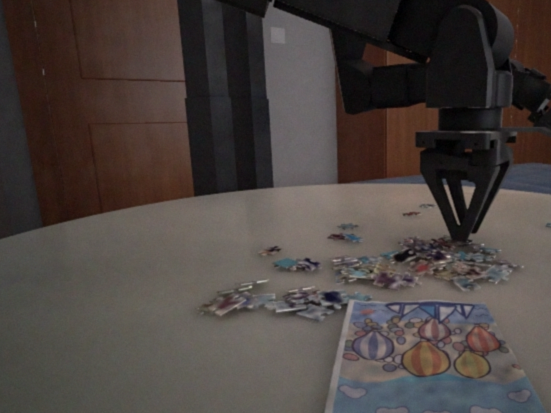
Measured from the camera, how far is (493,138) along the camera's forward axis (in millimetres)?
298

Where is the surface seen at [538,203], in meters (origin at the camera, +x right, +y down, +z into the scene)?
(0.372, -0.004, 0.514)

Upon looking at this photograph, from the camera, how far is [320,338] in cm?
24.0

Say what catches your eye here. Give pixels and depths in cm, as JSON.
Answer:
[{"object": "printed puzzle picture card", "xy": [463, 383], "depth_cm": 17.9}]

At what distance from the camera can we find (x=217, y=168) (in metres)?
0.798

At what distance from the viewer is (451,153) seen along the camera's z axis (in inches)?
13.97

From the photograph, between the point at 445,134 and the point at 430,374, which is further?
the point at 445,134

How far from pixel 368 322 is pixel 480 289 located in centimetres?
9.8

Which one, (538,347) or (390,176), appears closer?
(538,347)

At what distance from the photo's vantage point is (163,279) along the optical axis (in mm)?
355

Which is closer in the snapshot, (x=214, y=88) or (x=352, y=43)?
(x=214, y=88)

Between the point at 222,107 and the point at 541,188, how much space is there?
3.390ft

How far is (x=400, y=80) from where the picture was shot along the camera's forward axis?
2.556 feet

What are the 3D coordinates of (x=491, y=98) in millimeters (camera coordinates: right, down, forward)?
(172, -87, 296)

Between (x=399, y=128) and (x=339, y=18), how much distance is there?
6.172 ft

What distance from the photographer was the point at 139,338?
26.5cm

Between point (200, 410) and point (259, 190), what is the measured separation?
1.780ft

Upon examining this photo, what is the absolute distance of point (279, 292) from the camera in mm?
308
